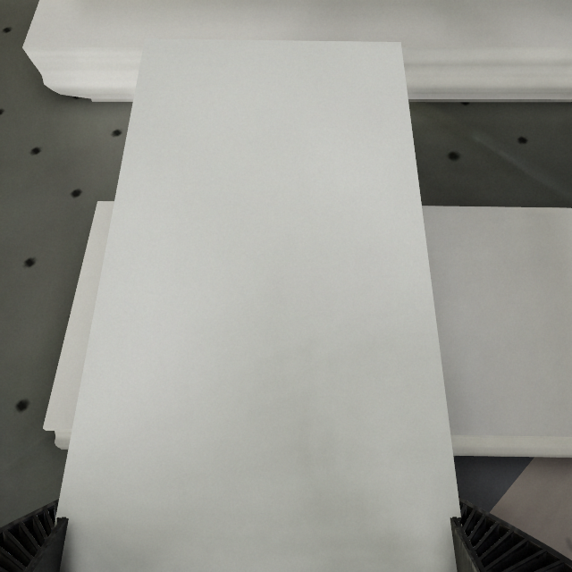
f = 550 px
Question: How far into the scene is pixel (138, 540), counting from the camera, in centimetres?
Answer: 13.3cm

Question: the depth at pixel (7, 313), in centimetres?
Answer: 25.7cm

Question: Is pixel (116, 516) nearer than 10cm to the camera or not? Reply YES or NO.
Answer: NO

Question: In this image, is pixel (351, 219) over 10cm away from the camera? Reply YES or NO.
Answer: YES

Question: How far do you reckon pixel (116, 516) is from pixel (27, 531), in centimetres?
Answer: 2.0cm

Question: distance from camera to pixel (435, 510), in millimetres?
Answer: 136mm

